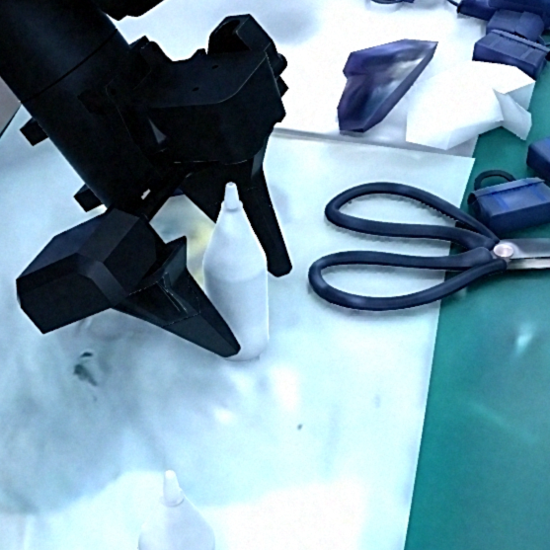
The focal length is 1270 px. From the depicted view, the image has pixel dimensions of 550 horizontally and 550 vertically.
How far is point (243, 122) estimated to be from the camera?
54.6 cm

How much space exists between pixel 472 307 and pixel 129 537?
0.23 meters

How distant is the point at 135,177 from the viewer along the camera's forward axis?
1.914 feet

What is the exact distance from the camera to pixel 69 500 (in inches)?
23.13

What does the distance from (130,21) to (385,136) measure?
0.737ft

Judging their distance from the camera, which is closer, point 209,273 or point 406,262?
point 209,273

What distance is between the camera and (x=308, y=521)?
57.7 cm

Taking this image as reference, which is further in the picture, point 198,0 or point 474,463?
point 198,0

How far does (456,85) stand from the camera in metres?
0.81

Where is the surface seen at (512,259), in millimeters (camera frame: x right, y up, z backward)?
(131, 9, -696)

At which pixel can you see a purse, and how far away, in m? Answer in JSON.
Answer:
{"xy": [498, 215], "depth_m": 0.710}

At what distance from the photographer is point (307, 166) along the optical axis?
77.3 centimetres

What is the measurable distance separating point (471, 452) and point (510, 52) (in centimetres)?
32.8

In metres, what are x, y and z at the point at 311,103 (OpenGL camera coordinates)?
(0.024, 0.112, -0.823)

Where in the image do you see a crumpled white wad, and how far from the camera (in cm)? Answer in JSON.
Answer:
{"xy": [443, 112], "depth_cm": 79.0}

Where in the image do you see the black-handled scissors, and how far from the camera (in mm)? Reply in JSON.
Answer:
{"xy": [512, 255], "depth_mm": 697}

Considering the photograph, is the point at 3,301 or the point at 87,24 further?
the point at 3,301

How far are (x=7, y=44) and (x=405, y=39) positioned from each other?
0.37m

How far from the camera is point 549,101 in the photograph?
821 mm

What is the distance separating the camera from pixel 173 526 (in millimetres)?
502
